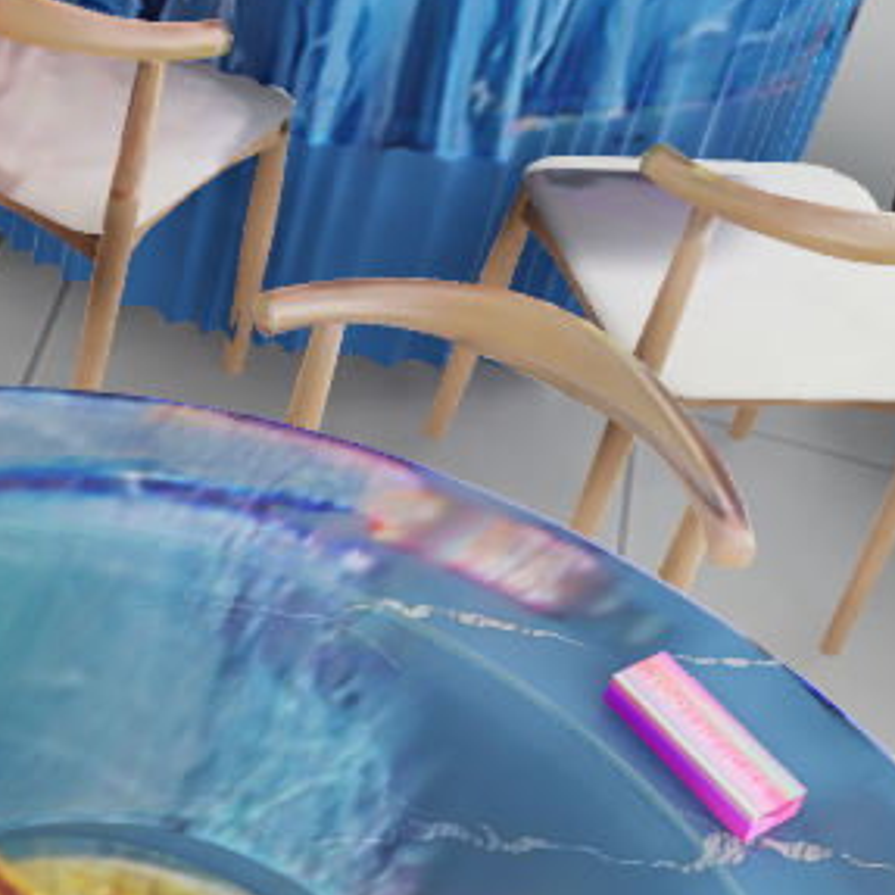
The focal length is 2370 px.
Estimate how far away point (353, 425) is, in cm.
313.4
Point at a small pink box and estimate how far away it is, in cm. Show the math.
Pixel: (700, 765)
Edge pixels: (627, 669), (781, 823)
Apparent size = sqrt((781 - 627)**2 + (823 - 669)**2) = 218 px
Real size ~ 15.7 cm
Depth = focal length * real size / apparent size = 2370 * 15.7 / 218 = 170.7 cm
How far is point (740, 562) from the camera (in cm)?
203.6
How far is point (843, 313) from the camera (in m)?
2.719
